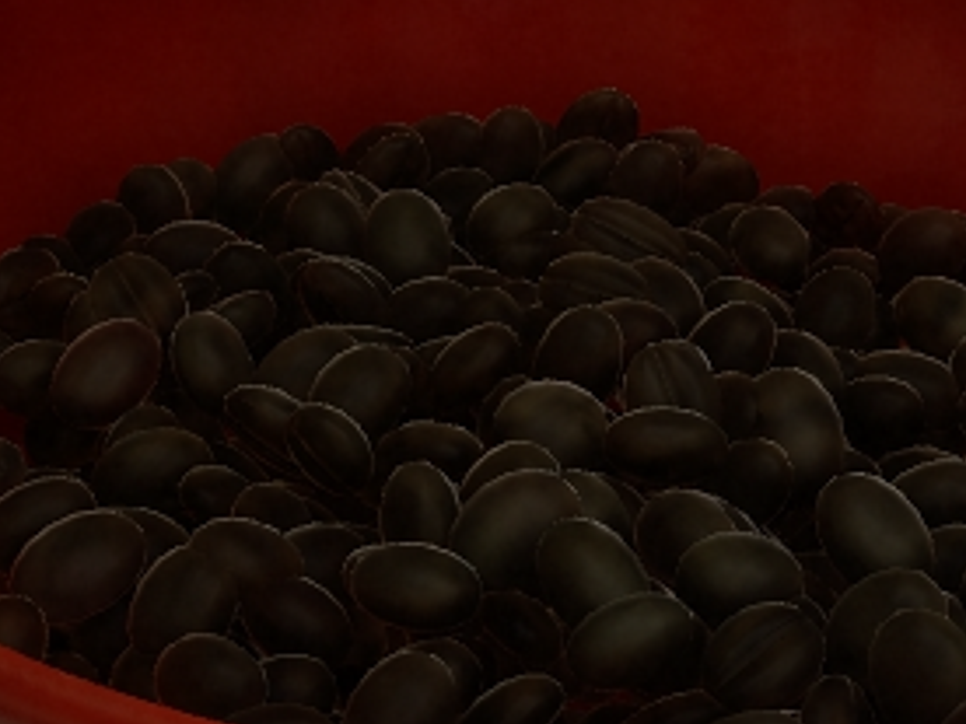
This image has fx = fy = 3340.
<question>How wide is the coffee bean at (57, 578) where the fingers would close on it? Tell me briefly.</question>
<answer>Looks like 10 millimetres.</answer>
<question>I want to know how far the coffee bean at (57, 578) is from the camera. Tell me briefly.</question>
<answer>263 millimetres or so.</answer>
